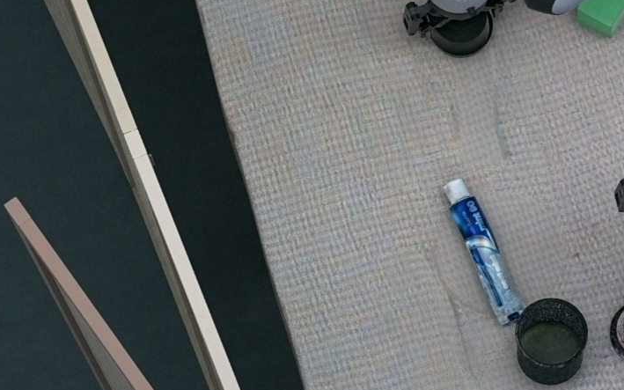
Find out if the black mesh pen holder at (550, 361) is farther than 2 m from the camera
Yep.
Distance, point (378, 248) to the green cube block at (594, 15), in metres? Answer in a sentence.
The distance is about 0.41 m.
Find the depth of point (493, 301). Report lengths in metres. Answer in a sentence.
I'd say 4.39 m.
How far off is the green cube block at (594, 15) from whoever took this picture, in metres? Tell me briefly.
Roughly 4.46 m.
